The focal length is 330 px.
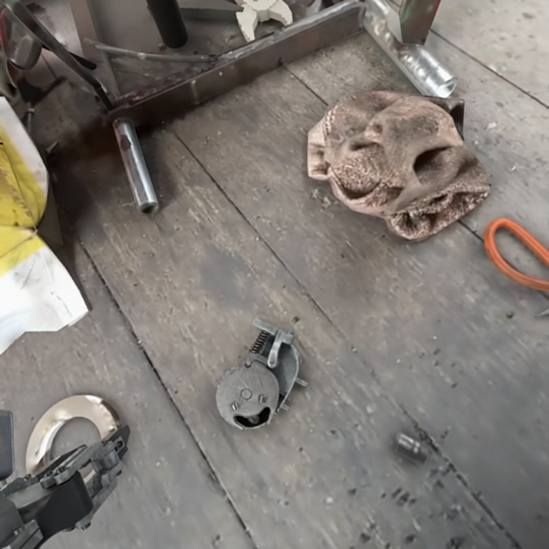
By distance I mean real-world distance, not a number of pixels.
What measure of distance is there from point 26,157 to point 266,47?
1.088 ft

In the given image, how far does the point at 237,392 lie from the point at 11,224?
29.4 cm

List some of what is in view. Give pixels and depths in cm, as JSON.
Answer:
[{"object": "orange handled scissors", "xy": [540, 253], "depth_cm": 33.5}, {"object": "grey metal mechanism", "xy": [269, 387], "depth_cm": 29.8}, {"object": "small metal cylinder", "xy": [409, 447], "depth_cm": 28.8}, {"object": "brown rag", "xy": [414, 167], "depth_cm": 33.5}]

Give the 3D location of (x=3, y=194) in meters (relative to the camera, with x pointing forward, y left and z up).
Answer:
(0.352, 0.290, 0.085)

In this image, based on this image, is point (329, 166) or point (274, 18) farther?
point (274, 18)

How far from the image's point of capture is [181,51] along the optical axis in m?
0.497

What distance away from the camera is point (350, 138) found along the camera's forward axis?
1.193ft

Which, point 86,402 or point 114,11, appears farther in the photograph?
point 114,11

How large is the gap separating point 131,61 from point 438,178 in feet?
1.576

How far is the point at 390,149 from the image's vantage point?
0.335m

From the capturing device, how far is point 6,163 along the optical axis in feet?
1.240

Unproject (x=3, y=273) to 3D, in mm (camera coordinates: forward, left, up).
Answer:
(399, 329, 1)

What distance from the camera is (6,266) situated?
39.3 cm

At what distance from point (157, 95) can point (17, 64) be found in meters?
0.188

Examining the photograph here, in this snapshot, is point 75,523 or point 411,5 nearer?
point 75,523

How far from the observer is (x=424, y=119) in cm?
32.6

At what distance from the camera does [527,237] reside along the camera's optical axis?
1.114ft

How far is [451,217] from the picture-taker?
35.4 cm
